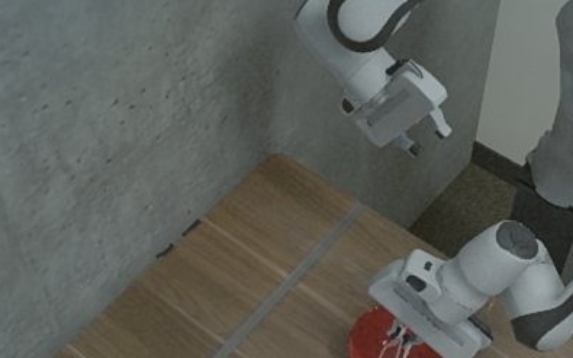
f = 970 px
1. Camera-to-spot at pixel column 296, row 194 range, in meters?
around 1.87 m
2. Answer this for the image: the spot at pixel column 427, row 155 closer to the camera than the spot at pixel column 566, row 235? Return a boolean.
false
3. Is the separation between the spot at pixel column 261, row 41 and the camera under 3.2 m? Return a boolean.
true
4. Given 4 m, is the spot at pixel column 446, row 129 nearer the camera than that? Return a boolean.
true
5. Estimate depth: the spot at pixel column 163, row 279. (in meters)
around 1.77 m
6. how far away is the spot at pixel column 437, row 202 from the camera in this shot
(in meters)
around 2.93 m
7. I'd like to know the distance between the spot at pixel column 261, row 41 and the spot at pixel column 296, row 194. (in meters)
around 0.32 m
